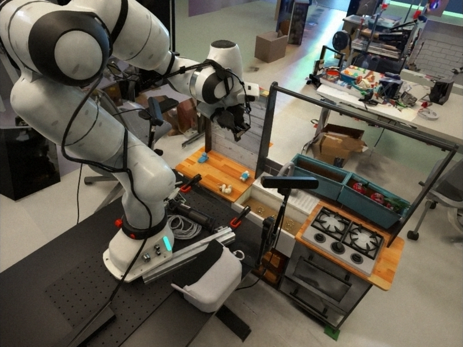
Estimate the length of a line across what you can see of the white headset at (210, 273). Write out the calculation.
Physical span ≈ 15.3 cm
Endpoints: (193, 260), (232, 291)
Span in pixels = sqrt((232 - 193)^2 + (291 - 260)^2) = 50 px
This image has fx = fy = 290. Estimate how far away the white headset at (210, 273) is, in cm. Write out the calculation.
Distance from the camera = focal length * physical span / span in pixels = 290 * 15.3 / 50 = 88.7 cm
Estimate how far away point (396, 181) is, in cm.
241.0
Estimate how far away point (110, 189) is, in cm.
218.9
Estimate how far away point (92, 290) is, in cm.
87.3
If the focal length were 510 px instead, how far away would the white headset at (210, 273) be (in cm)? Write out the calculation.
Distance from the camera = focal length * physical span / span in pixels = 510 * 15.3 / 50 = 156.1 cm
